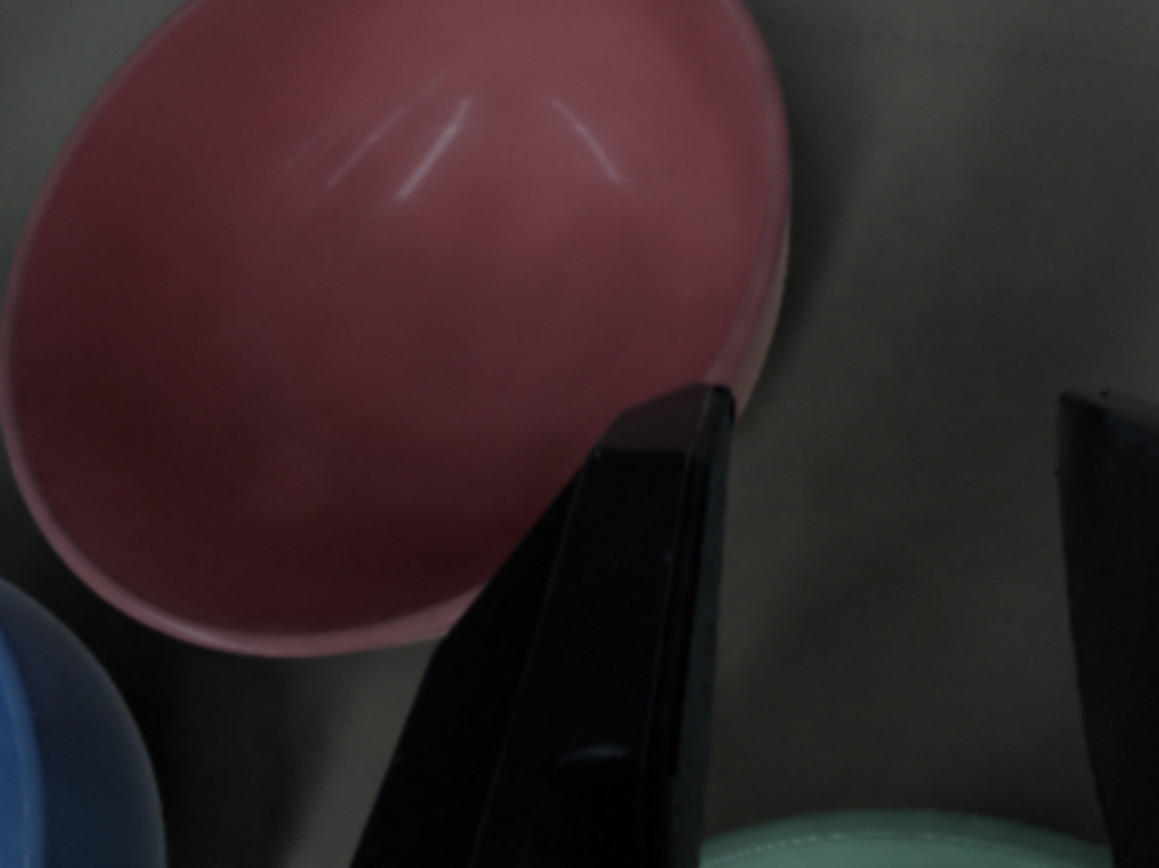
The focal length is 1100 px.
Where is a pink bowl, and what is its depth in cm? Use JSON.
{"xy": [237, 448], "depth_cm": 20.6}
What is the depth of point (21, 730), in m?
0.150
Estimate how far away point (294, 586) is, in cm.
18.3
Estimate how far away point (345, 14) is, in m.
0.213
